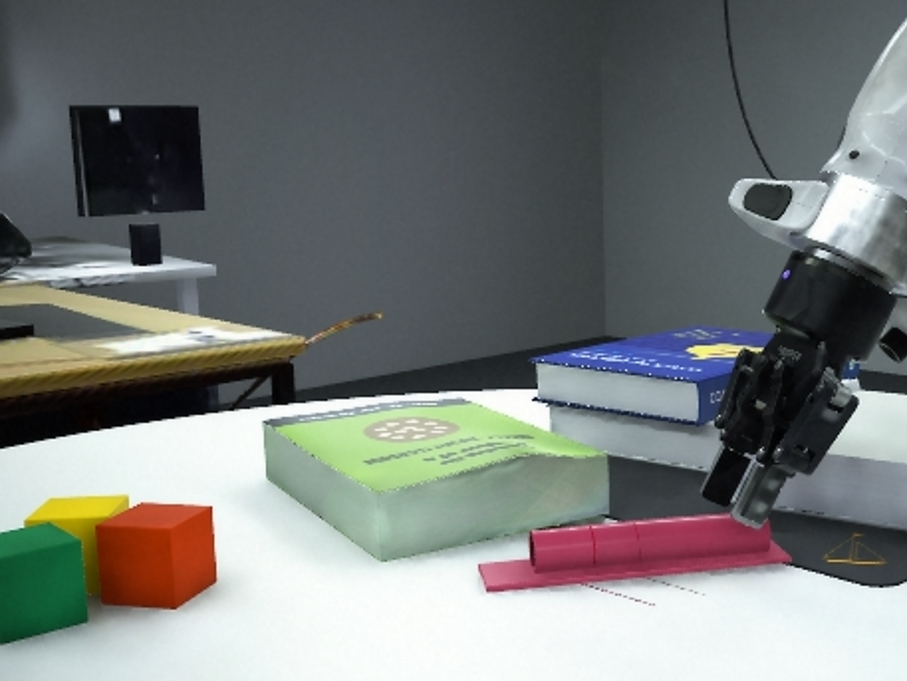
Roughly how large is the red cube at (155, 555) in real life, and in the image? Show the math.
Actual size ≈ 7.0 cm
Opposite edges: (97, 555), (215, 555)
Size in pixels = 215 − 97 = 118 px
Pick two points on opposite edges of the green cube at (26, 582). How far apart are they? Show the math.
Actual size ≈ 6.4 cm
Opposite edges: (15, 530), (37, 634)
Size in pixels = √((37 − 15)² + (634 − 530)²) = 106 px
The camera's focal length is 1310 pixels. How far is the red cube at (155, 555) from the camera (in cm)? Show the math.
Depth = focal length × actual size ÷ size in pixels = 1310 × 7.0 ÷ 118 = 77.7 cm
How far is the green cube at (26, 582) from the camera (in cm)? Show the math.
Depth = focal length × actual size ÷ size in pixels = 1310 × 6.4 ÷ 106 = 79.1 cm
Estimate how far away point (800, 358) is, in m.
0.82
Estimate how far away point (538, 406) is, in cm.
133.2
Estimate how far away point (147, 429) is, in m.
1.26
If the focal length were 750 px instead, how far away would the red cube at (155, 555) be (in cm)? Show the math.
Depth = focal length × actual size ÷ size in pixels = 750 × 7.0 ÷ 118 = 44.5 cm
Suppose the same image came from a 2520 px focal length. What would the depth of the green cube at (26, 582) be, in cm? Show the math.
Depth = focal length × actual size ÷ size in pixels = 2520 × 6.4 ÷ 106 = 152.2 cm
